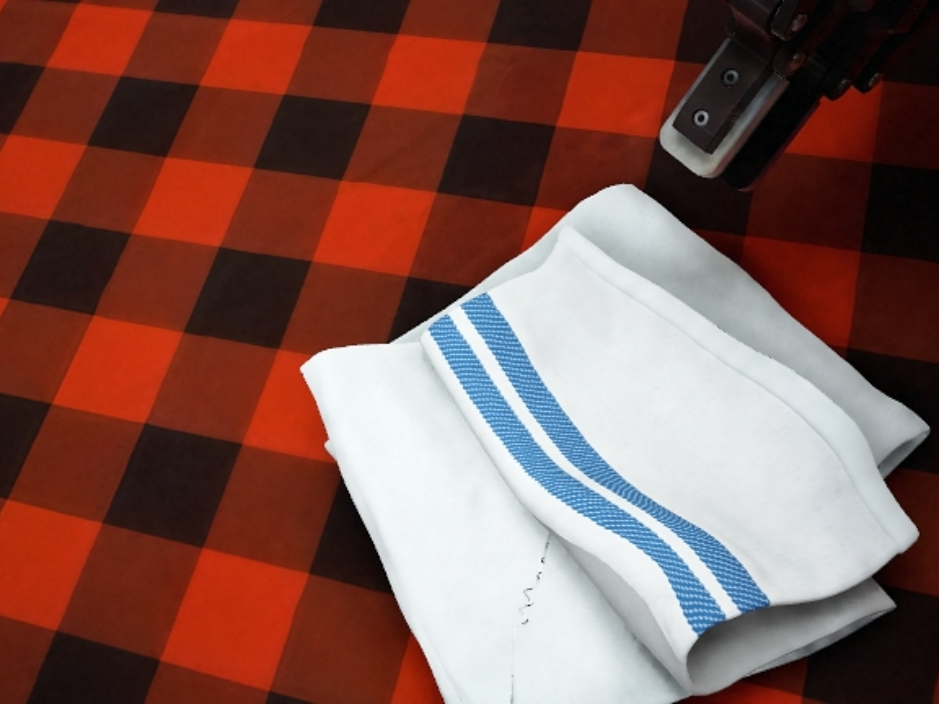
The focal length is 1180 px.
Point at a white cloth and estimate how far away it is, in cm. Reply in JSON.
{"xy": [524, 432], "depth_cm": 36.5}
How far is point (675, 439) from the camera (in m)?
0.364
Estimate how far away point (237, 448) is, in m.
0.426
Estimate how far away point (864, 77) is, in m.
0.377
